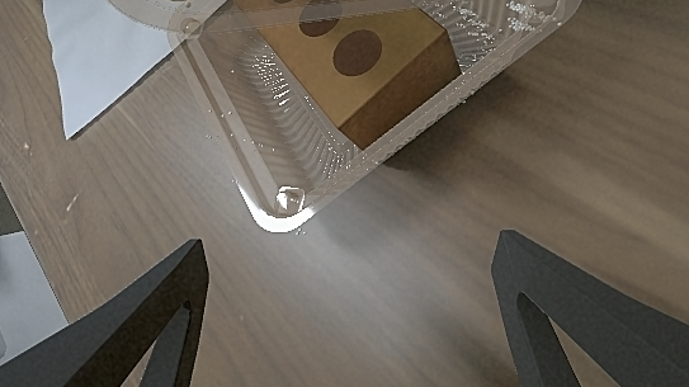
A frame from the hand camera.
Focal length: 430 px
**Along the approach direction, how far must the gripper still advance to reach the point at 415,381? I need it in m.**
Roughly 0.014 m ahead of the tips.

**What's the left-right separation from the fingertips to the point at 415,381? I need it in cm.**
2.9 cm to the right or so.

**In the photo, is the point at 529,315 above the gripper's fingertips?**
No.

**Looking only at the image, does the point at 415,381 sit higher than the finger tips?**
No.

